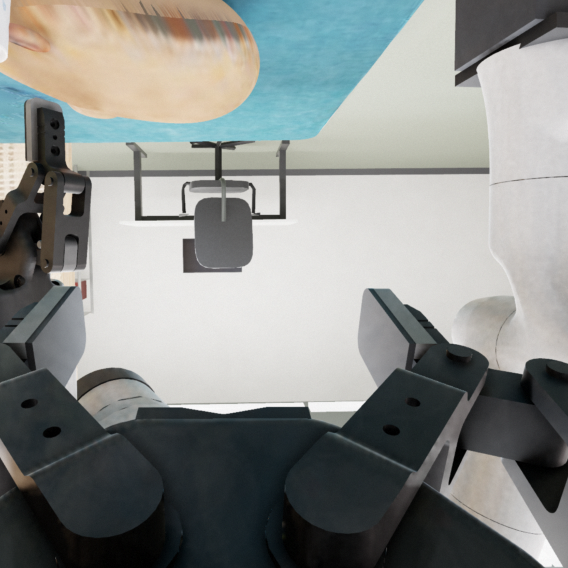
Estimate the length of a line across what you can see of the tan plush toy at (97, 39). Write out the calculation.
Physical size ≈ 17.9 cm
Edges: (8, 25), (259, 67)
Size in pixels = √((259 − 8)² + (67 − 25)²) = 254 px
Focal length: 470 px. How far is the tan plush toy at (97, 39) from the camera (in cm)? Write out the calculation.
Distance = focal length × physical size / size in pixels = 470 × 17.9 / 254 = 33.1 cm
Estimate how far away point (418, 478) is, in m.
0.064
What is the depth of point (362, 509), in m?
0.054
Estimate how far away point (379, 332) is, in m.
0.129
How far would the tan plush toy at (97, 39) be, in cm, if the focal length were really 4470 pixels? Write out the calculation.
Distance = focal length × physical size / size in pixels = 4470 × 17.9 / 254 = 315.0 cm
